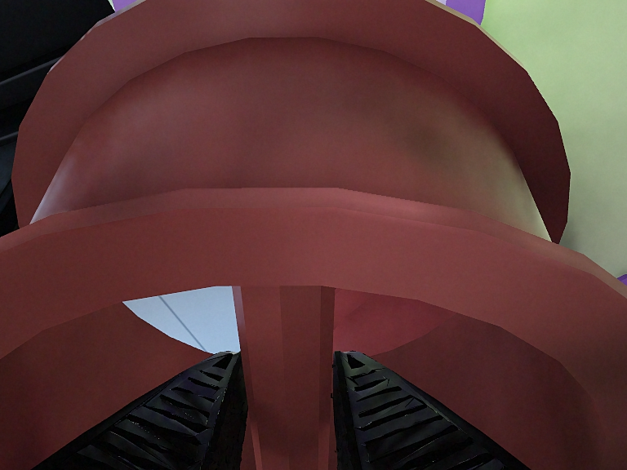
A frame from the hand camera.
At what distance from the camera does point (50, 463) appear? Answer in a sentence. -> The camera sees point (50, 463) at a depth of 3.1 inches.
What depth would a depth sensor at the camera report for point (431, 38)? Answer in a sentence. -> The distance from the camera to point (431, 38) is 3.9 inches.
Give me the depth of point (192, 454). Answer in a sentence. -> The picture puts point (192, 454) at a depth of 3.2 inches.
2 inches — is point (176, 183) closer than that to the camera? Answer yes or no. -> no
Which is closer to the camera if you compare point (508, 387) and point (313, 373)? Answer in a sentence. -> Of point (508, 387) and point (313, 373), the one in front from the camera's view is point (313, 373).
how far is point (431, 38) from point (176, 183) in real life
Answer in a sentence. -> The segment joining point (176, 183) and point (431, 38) has a length of 2.0 inches.
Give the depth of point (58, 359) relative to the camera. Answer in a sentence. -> Looking through the camera, point (58, 359) is about 4.7 inches away.
